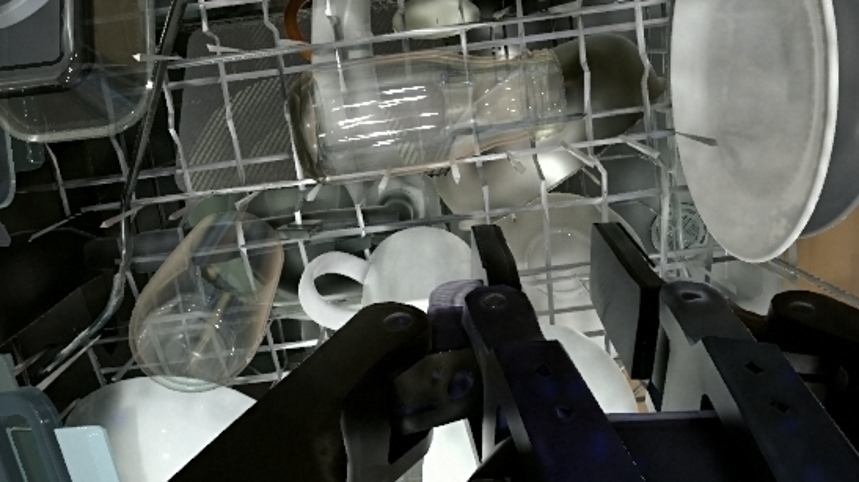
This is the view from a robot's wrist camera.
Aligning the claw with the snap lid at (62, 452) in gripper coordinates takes 23.1cm left and 19.2cm down.
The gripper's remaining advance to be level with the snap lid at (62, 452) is 15.8cm.
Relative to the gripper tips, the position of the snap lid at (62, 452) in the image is lower.
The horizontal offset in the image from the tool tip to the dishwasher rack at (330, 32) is 8.8cm left.
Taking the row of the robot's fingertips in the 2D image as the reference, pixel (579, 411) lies below it.
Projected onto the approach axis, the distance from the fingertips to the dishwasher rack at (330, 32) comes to 34.5cm.
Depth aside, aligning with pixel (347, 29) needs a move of 7.5cm left and 2.0cm up.
